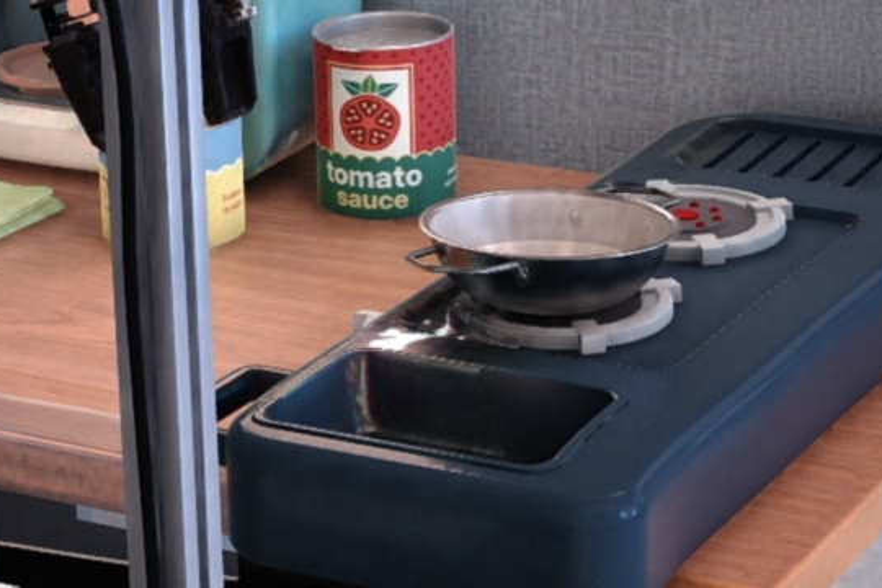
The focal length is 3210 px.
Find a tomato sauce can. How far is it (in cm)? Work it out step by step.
Location: (402, 98)
Edges: (315, 117), (455, 113)
Size in the image = √((455 - 315)² + (117 - 113)²) = 140 px
Physical size ≈ 6.4 cm
Depth = focal length × physical size / size in the image = 3210 × 6.4 / 140 = 146.7 cm
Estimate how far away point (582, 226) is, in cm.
124.9
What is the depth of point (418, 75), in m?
1.44
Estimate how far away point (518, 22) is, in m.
1.53
